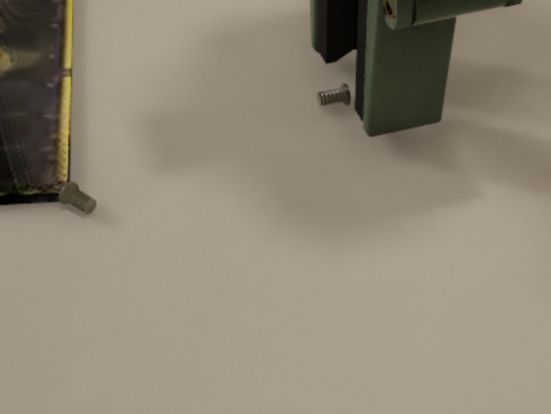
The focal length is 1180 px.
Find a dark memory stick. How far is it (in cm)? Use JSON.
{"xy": [24, 97], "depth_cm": 34.8}
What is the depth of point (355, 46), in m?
0.361
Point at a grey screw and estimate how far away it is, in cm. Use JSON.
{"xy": [86, 202], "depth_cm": 31.0}
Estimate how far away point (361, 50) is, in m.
0.321
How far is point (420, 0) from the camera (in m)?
0.273
